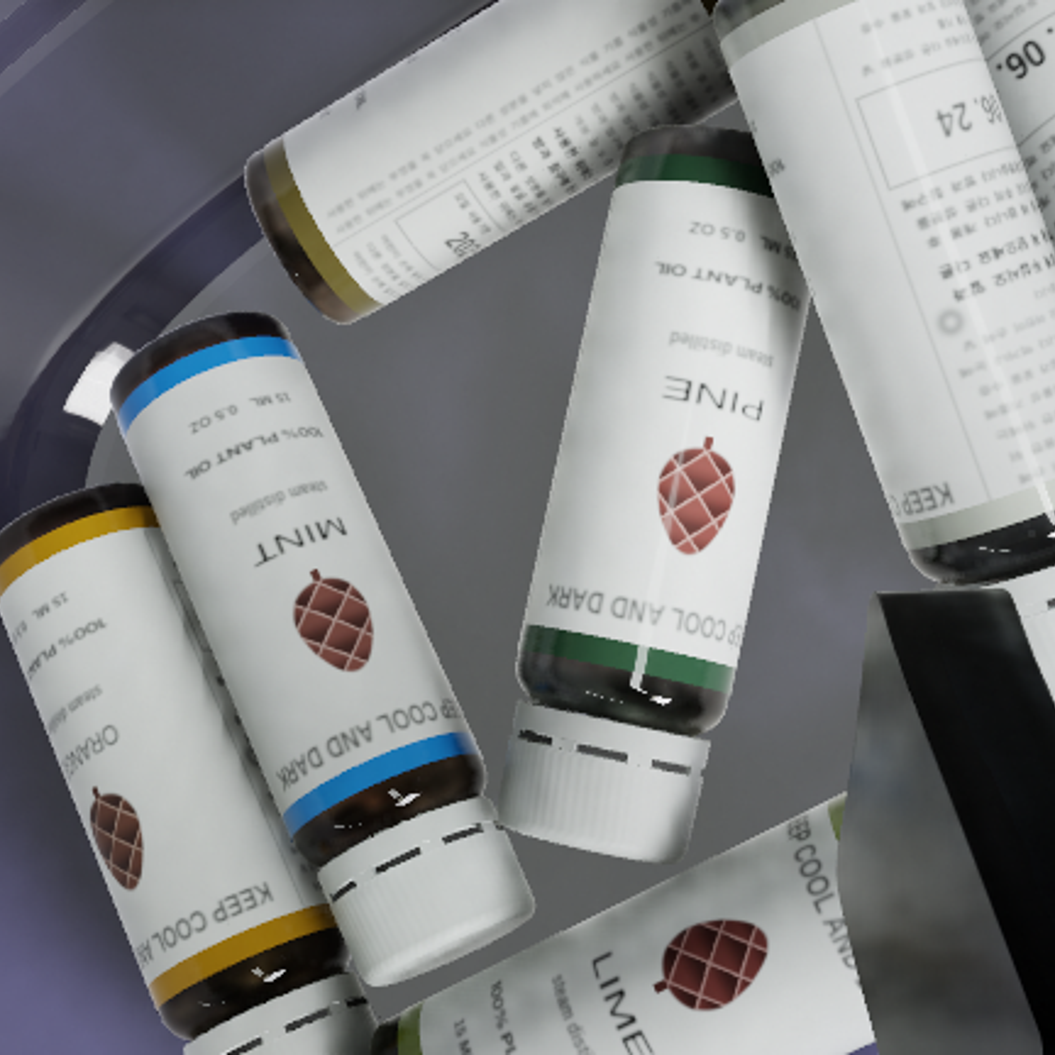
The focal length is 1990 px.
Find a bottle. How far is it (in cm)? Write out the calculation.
Location: (1053, 477)
Edges: (815, 307), (1045, 222)
Apparent size = √((1045 − 815)² + (307 − 222)²) = 245 px
Physical size ≈ 2.3 cm
Distance = focal length × physical size / apparent size = 1990 × 2.3 / 245 = 18.7 cm
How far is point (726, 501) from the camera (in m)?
0.210
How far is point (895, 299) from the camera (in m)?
0.193
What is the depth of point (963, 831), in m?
0.091
